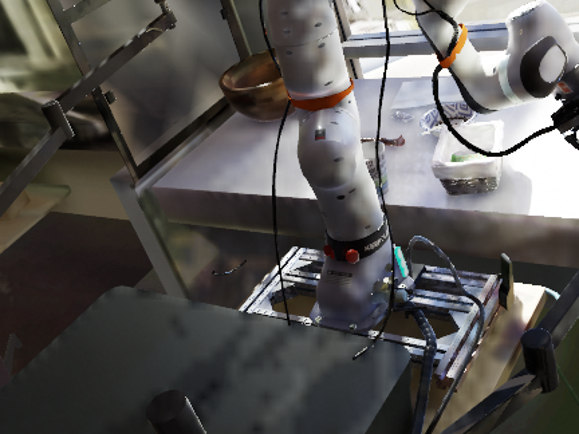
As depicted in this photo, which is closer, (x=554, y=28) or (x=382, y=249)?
(x=554, y=28)

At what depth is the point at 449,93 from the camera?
2115 mm

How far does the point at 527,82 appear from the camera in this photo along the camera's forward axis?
1.247m

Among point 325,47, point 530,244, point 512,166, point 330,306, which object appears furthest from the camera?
point 512,166

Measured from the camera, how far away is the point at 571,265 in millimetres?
1569

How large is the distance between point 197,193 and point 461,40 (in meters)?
1.010

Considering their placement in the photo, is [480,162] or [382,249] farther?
[480,162]

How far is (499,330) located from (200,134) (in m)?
1.343

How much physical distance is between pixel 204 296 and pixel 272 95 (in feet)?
2.373

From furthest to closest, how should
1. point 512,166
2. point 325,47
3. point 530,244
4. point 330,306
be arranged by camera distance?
point 512,166 > point 530,244 > point 330,306 > point 325,47

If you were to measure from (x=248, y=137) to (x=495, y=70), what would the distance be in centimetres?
110.9

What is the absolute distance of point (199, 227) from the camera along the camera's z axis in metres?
2.455

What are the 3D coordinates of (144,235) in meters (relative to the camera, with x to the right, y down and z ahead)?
(-0.462, 0.058, 2.388)

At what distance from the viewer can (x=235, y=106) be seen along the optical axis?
230.2cm

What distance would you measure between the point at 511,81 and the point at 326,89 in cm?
31.2

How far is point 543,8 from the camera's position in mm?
1274

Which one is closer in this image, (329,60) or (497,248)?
(329,60)

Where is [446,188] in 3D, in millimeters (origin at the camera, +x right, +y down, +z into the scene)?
(353, -65, 1683)

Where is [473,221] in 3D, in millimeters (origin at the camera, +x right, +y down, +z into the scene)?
(402, 10, 1639)

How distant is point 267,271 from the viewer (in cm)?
276.3

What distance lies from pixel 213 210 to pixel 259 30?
2.403 feet

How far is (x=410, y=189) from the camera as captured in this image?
1770mm

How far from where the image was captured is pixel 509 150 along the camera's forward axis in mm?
1339
